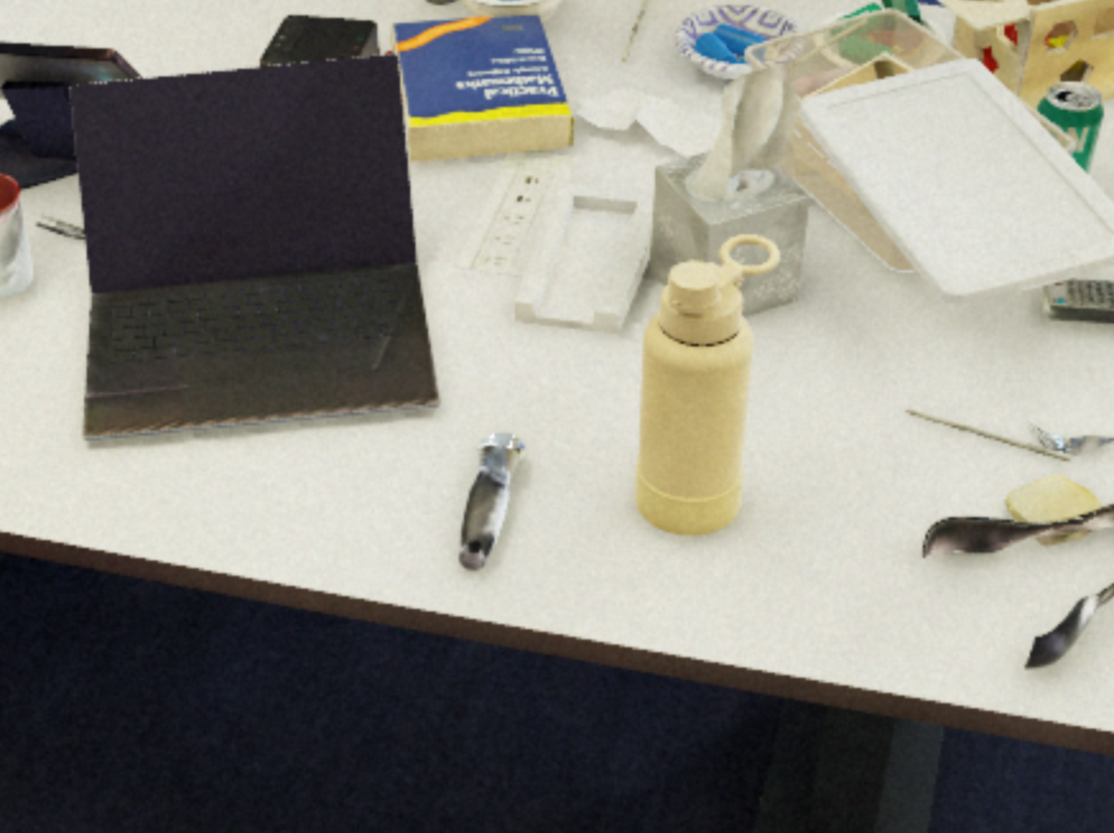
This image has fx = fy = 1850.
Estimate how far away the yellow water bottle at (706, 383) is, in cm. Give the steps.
Physical size ~ 8.8 cm
Edges: (642, 373), (749, 390)
Size in pixels = sqrt((749 - 642)**2 + (390 - 373)**2) = 108 px
Distance from the camera = focal length * physical size / size in pixels = 1850 * 8.8 / 108 = 150.7 cm
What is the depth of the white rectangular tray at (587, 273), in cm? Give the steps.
Physical size ~ 12.1 cm
Edges: (535, 241), (641, 276)
Size in pixels = sqrt((641 - 535)**2 + (276 - 241)**2) = 112 px
Distance from the camera = focal length * physical size / size in pixels = 1850 * 12.1 / 112 = 199.9 cm
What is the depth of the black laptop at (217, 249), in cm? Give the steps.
Physical size ~ 34.5 cm
Edges: (87, 262), (415, 230)
Size in pixels = sqrt((415 - 87)**2 + (262 - 230)**2) = 330 px
Distance from the camera = focal length * physical size / size in pixels = 1850 * 34.5 / 330 = 193.4 cm
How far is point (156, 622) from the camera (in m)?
2.632
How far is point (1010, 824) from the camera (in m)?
2.270
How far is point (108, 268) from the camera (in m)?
1.941
